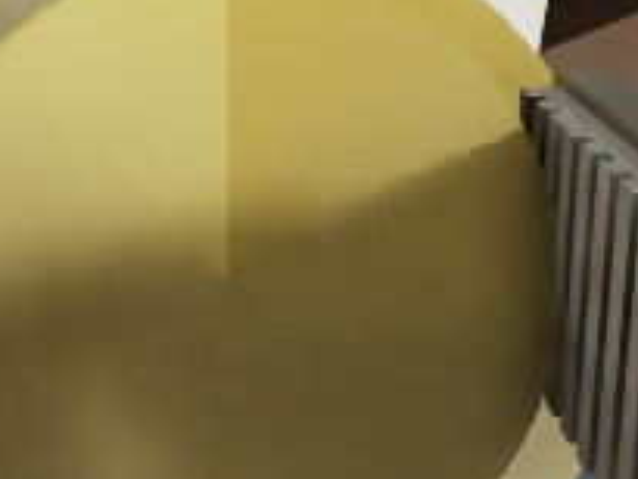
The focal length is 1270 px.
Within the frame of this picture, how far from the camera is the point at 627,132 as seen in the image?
88 millimetres

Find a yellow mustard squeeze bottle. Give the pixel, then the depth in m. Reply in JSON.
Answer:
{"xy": [178, 293], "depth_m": 0.093}

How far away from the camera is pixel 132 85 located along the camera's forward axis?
0.094m

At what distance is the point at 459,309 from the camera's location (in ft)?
0.310

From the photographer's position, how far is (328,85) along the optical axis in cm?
9.5

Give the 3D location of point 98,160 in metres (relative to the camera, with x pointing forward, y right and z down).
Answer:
(0.093, -0.016, -0.006)

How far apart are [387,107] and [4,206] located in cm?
2.9

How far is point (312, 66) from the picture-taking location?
0.095 metres

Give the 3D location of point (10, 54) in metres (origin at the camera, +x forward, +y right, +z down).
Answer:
(0.093, -0.023, -0.014)

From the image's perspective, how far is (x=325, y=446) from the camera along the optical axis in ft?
0.306

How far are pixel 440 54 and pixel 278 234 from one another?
0.018 metres

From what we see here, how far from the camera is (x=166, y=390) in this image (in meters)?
0.093

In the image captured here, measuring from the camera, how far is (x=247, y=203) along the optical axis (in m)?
0.094

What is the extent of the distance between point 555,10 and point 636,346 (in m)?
0.775
